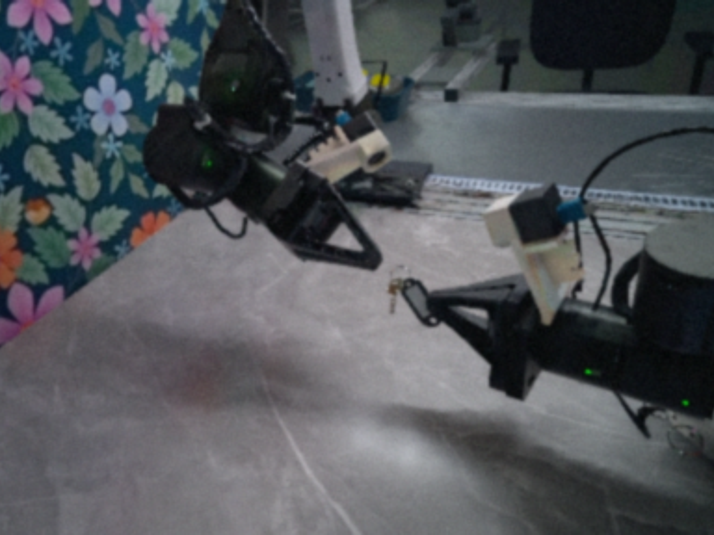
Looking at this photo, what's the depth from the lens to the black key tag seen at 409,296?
Roughly 0.480 m from the viewpoint.
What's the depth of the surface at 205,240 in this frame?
It's 0.767 m away.
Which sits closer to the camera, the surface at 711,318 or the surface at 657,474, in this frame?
Pretty sure it's the surface at 711,318.
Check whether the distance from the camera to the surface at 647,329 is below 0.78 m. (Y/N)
Y
